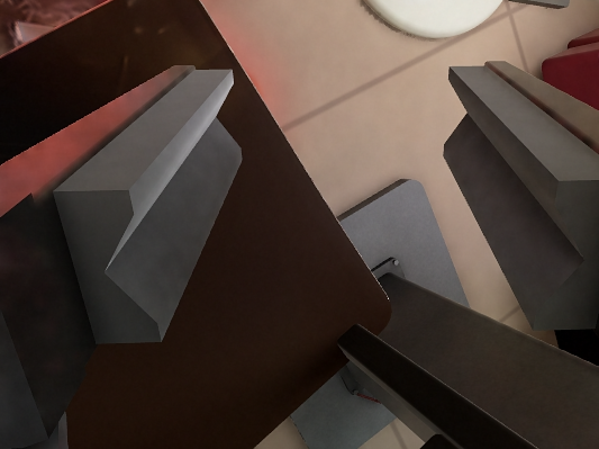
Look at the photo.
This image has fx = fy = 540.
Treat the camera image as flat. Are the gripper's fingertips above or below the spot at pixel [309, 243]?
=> above
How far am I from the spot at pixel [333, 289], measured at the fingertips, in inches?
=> 16.7
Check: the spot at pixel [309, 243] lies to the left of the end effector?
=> yes
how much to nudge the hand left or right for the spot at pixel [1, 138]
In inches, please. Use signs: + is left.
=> 9.6
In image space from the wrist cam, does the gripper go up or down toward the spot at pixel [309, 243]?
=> down
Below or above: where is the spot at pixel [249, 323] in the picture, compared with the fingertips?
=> below
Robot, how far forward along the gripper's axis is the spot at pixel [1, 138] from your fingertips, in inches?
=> 10.6
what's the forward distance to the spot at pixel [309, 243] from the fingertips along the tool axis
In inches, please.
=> 13.2
